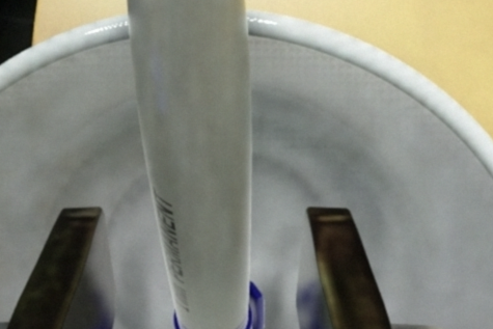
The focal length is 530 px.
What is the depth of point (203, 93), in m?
0.057
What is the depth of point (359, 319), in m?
0.062
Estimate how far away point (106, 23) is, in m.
0.067
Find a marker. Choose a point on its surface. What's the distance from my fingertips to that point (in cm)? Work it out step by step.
Where the fingertips would meet: at (206, 253), depth ≈ 9.2 cm
Marker: at (212, 250), depth ≈ 8.1 cm
Forward = object depth - fingertip depth = 8.1 - 9.2 = -1.1 cm
Right of the fingertips ≈ 0.1 cm
Down from the fingertips ≈ -0.2 cm
Straight-line distance = √(forward² + right² + down²) = √((-1.1)² + 0.1² + (-0.2)²) = 1.1 cm
